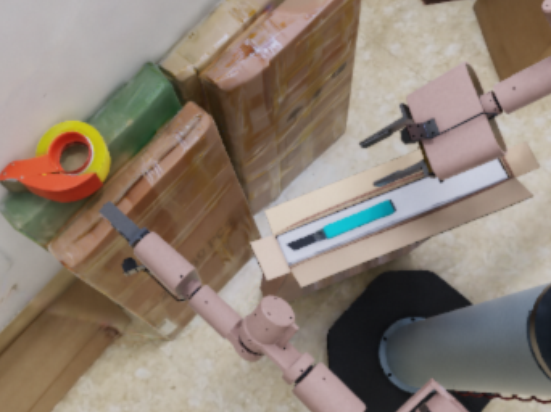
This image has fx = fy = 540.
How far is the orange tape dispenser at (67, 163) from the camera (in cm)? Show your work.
True size ~ 15.9 cm
Edges: (35, 192), (101, 135)
Size in pixels = sqrt((101 - 35)**2 + (192 - 135)**2) = 87 px
Depth = focal length * true size / size in pixels = 540 * 15.9 / 87 = 98.7 cm
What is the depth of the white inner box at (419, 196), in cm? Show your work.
True size ~ 44.1 cm
Edges: (282, 251), (500, 165)
Size in pixels = sqrt((500 - 282)**2 + (251 - 165)**2) = 234 px
Depth = focal length * true size / size in pixels = 540 * 44.1 / 234 = 101.8 cm
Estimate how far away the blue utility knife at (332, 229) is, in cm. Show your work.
True size ~ 20.4 cm
Edges: (291, 247), (394, 204)
Size in pixels = sqrt((394 - 291)**2 + (247 - 204)**2) = 112 px
Depth = focal length * true size / size in pixels = 540 * 20.4 / 112 = 98.4 cm
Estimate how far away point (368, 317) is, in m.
1.55
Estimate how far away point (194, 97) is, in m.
1.15
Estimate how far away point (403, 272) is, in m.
1.58
